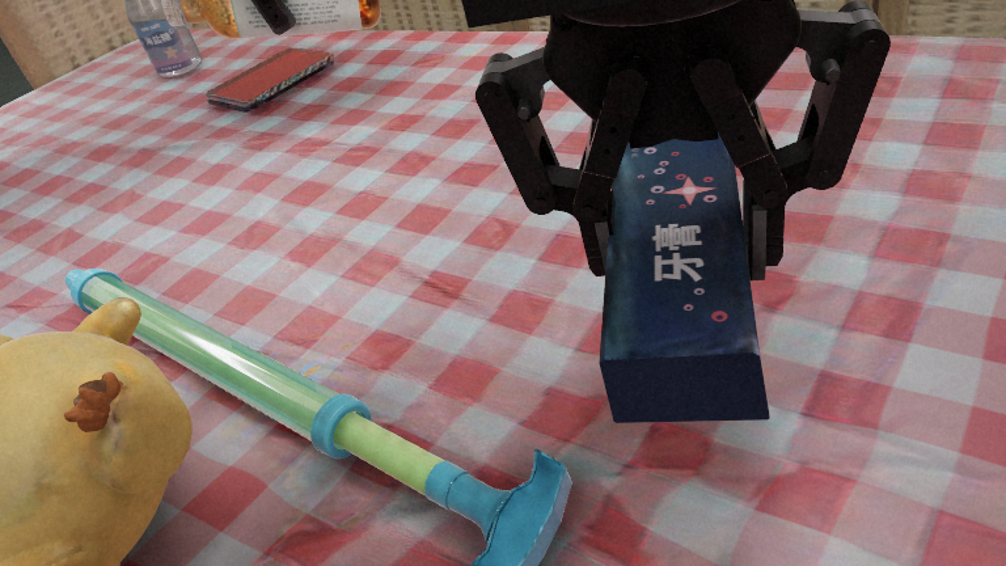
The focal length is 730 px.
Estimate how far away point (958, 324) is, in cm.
35.1
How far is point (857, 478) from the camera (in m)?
0.299
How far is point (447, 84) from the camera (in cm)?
70.8
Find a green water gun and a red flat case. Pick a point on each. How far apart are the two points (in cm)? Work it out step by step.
Green water gun: pixel (232, 363), depth ≈ 39.3 cm
Red flat case: pixel (248, 93), depth ≈ 75.9 cm
Difference in the image plane ≈ 27.0 cm
Depth difference = 75.9 - 39.3 = 36.6 cm
Total distance = sqrt(difference in the image plane^2 + depth difference^2) = sqrt(27.0^2 + 36.6^2) = 45.5 cm
